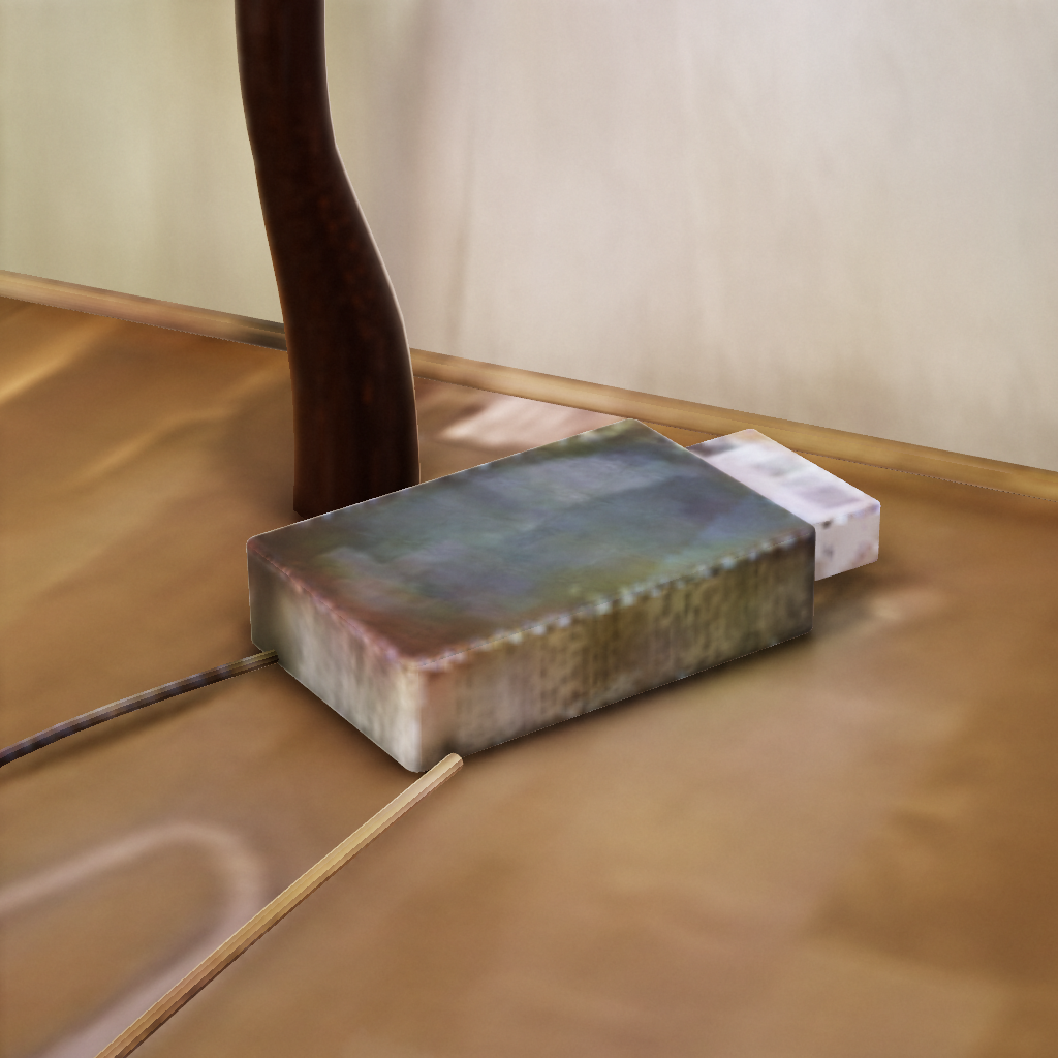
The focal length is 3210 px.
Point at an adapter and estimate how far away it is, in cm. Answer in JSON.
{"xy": [492, 630], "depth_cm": 88.3}
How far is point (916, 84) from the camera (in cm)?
100.3
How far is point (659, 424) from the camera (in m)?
1.09
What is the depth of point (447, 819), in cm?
86.1
